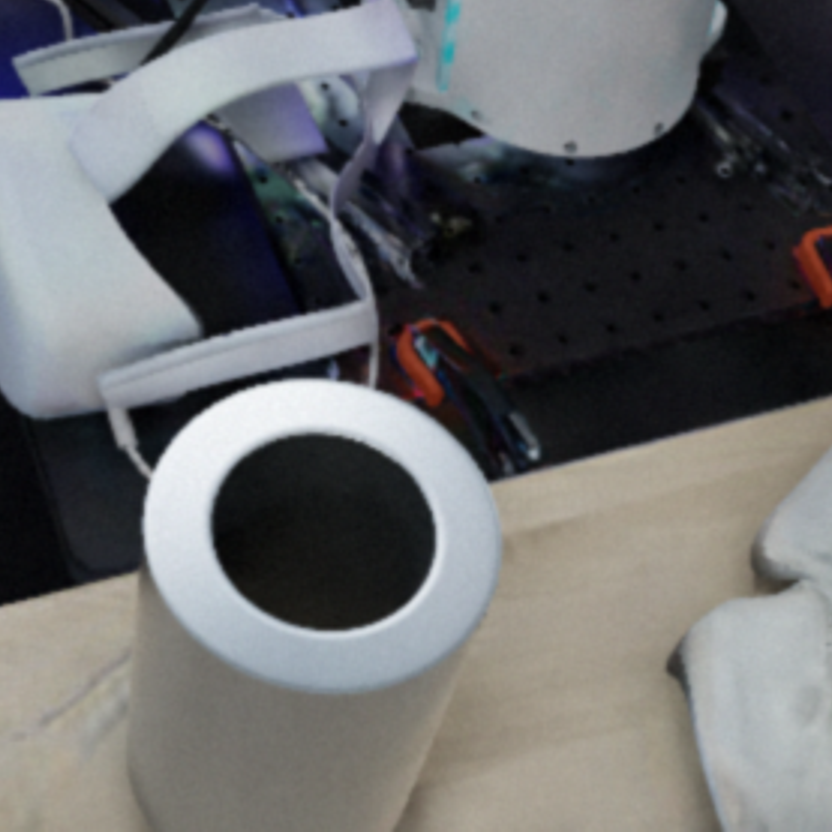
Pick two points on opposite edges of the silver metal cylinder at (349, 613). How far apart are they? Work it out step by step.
Actual size ≈ 9.4 cm
Opposite edges: (138, 596), (479, 624)
Size in the image = √((479 − 138)² + (624 − 596)²) = 342 px
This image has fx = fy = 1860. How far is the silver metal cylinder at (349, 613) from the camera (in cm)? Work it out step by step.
Depth = focal length × actual size ÷ size in the image = 1860 × 9.4 ÷ 342 = 51.1 cm
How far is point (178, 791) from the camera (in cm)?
57.8
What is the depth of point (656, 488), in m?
0.720
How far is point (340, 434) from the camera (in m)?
0.535
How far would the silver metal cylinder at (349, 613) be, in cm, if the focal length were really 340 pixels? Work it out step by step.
Depth = focal length × actual size ÷ size in the image = 340 × 9.4 ÷ 342 = 9.3 cm
